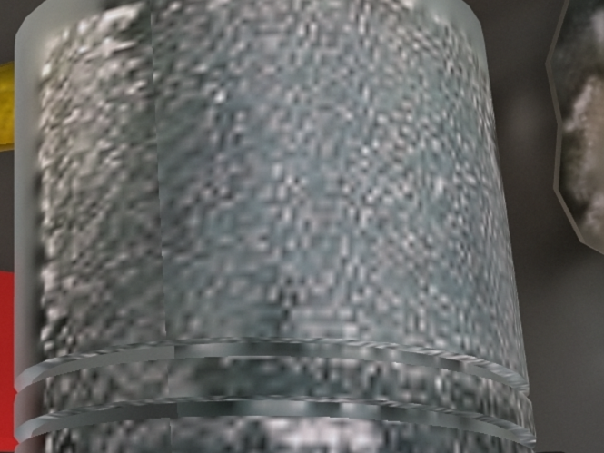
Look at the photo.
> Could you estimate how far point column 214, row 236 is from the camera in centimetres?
9.7
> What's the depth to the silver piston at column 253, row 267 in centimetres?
9.6
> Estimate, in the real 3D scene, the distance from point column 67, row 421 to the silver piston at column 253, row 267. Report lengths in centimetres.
2.6
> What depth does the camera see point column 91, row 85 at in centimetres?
10.8
